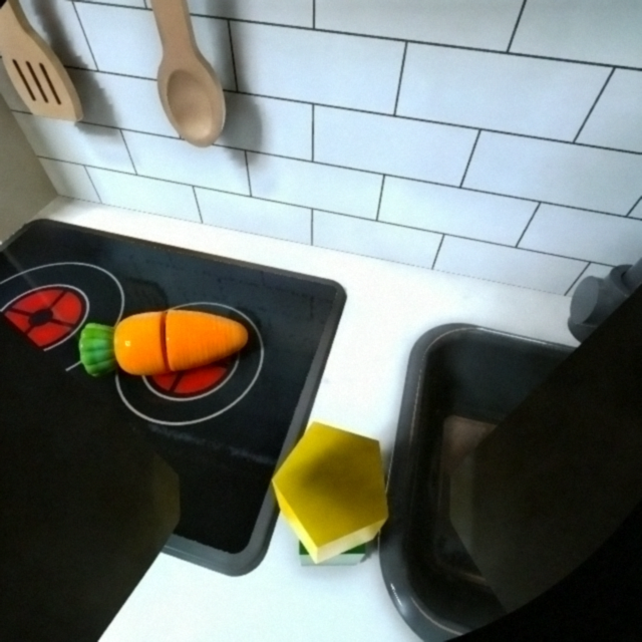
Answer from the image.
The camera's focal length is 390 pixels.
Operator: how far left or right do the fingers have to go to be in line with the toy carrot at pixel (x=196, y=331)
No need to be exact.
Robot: left by 0.07 m
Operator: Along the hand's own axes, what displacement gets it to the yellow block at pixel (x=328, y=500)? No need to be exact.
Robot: right by 0.00 m / down by 0.02 m / forward by 0.03 m
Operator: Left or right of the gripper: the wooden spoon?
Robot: left
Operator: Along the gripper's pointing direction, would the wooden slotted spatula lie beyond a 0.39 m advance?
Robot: no
